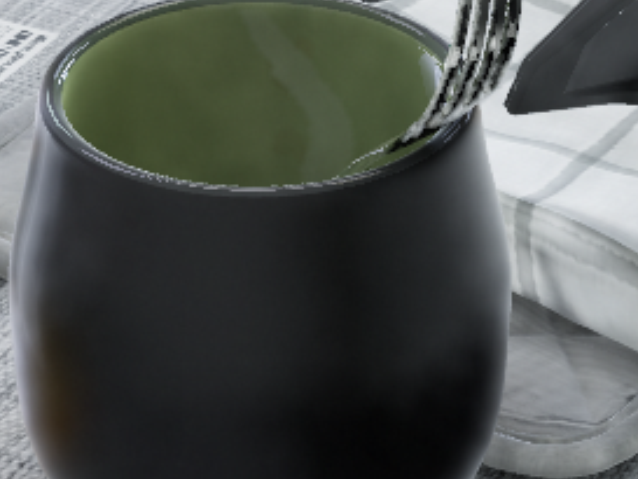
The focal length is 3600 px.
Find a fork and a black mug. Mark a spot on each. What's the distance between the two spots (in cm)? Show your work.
Fork: pixel (498, 40), depth ~ 68.0 cm
Black mug: pixel (241, 314), depth ~ 69.9 cm
Difference across the image ~ 7.1 cm
Depth difference = 69.9 - 68.0 = 1.9 cm
Total distance = sqrt(difference across the image**2 + depth difference**2) = sqrt(7.1**2 + 1.9**2) = 7.3 cm
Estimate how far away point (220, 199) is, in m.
0.691
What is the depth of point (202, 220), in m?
0.693
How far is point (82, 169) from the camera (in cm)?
70.5
